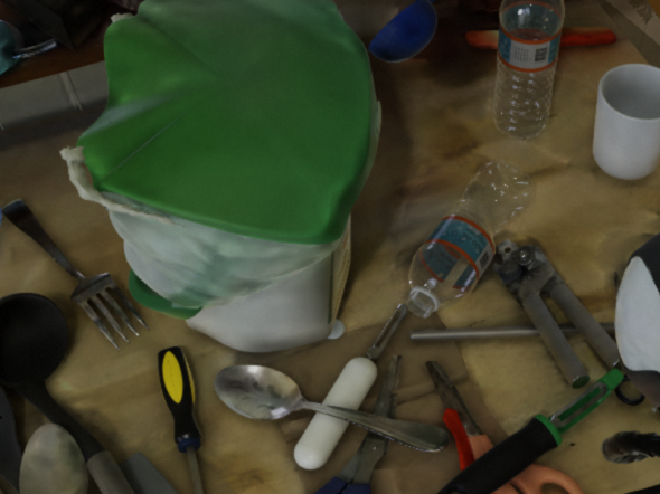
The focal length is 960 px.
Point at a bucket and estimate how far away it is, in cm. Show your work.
Position in the image: (234, 130)
Edges: (80, 136), (363, 187)
Size in pixels = sqrt((363 - 80)**2 + (187 - 136)**2) = 288 px
Real size ~ 20.8 cm
Distance = focal length * real size / size in pixels = 960 * 20.8 / 288 = 69.3 cm
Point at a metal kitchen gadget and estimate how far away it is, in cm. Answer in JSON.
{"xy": [528, 274], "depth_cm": 89.6}
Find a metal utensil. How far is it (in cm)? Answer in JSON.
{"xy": [52, 469], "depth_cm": 74.7}
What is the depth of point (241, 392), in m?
0.83
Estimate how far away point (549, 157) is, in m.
1.01
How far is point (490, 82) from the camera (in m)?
1.08
